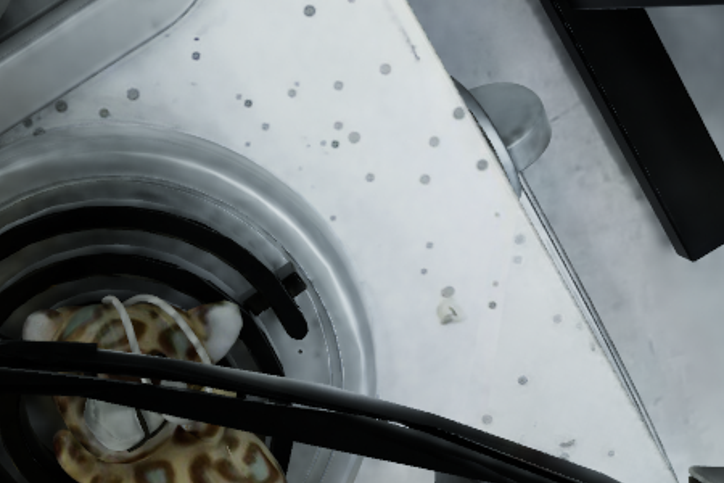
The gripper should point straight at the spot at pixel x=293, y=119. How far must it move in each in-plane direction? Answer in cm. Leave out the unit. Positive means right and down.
(2.0, -7.2)
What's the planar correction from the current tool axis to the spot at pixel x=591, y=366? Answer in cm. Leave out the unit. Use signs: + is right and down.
(10.2, -0.7)
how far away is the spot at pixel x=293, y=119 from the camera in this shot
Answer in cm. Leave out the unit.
21.4
